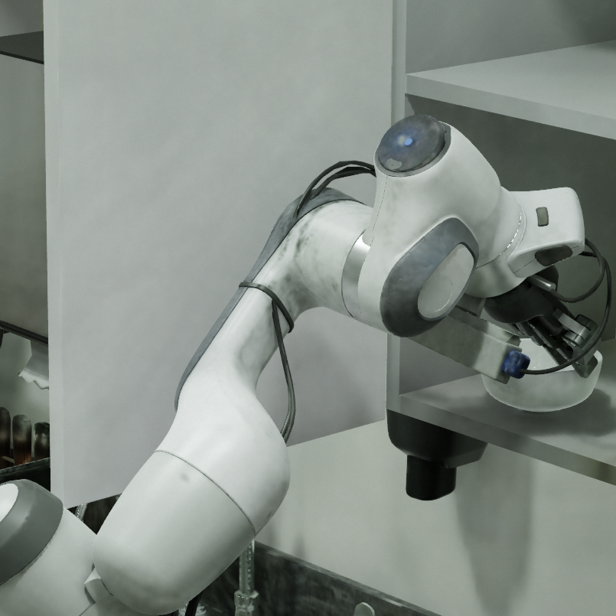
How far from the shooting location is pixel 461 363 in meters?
2.536

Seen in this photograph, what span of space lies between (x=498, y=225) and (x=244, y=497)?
1.132 feet

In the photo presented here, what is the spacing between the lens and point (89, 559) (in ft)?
7.828

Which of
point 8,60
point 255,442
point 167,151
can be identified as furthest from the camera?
point 8,60

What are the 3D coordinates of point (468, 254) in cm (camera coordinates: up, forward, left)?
(4.6, 246.1, -13.7)

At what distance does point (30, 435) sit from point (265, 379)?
1130 millimetres

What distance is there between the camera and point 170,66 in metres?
2.503

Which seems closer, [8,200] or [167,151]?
[167,151]

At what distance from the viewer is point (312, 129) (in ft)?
8.648

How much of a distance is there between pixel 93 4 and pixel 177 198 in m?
0.203

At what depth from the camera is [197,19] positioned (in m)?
2.513

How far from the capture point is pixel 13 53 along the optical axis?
337.6 cm

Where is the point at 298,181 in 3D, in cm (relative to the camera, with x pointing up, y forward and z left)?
(11.6, 263.7, 0.8)

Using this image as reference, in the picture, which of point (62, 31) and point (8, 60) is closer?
point (62, 31)

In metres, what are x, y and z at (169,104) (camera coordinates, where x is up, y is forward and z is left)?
(0.177, 2.511, 0.121)

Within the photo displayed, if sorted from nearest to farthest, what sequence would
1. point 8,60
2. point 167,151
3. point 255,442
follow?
point 255,442, point 167,151, point 8,60

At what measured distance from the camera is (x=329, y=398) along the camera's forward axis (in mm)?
2723

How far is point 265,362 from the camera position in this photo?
250.4 centimetres

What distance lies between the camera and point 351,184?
2685mm

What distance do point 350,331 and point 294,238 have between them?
24.3 centimetres

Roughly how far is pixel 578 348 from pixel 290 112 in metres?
0.337

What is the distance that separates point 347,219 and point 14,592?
1.416ft
